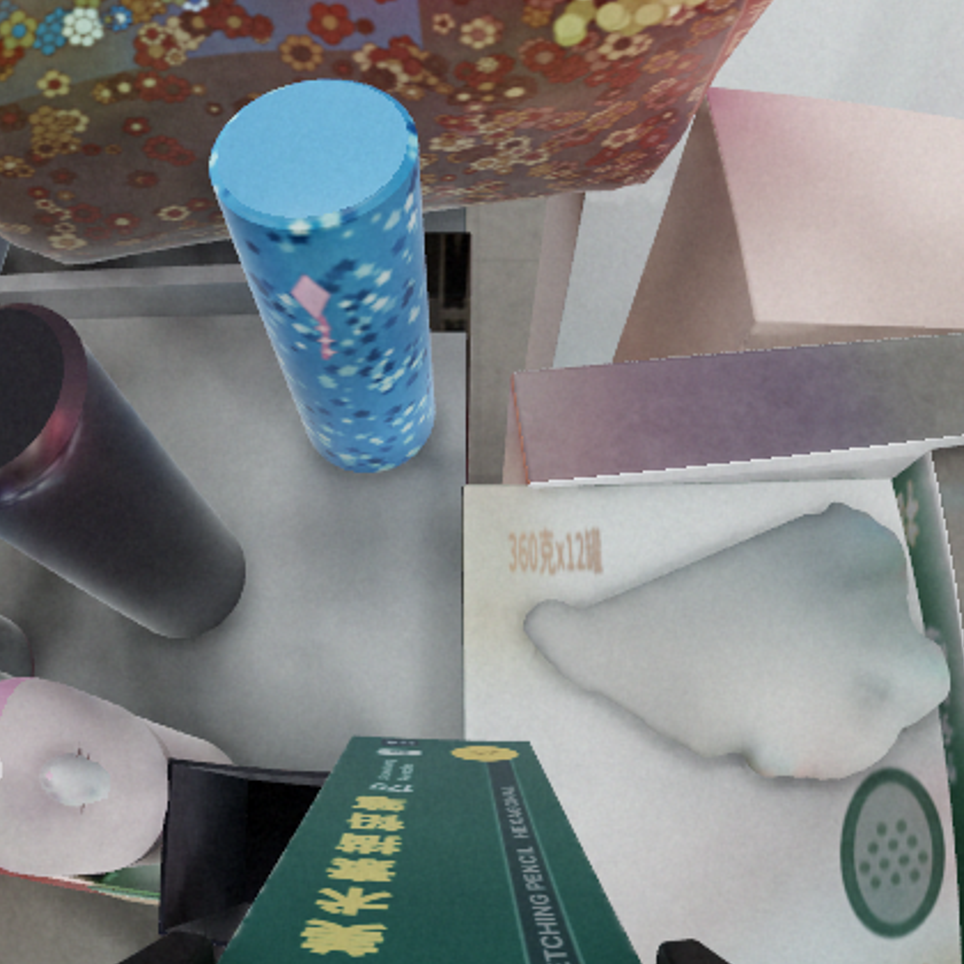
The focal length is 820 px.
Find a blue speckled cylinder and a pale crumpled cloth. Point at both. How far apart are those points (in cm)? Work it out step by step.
Blue speckled cylinder: at (340, 281), depth ~ 24.9 cm
Pale crumpled cloth: at (703, 669), depth ~ 28.0 cm
Difference across the image ~ 18.3 cm
Depth difference = 28.0 - 24.9 = 3.1 cm
Distance = sqrt(difference across the image**2 + depth difference**2) = sqrt(18.3**2 + 3.1**2) = 18.6 cm
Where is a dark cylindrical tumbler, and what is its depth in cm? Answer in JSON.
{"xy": [3, 448], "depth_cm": 19.1}
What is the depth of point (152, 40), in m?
0.273
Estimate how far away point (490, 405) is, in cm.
191.6
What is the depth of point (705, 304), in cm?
47.7
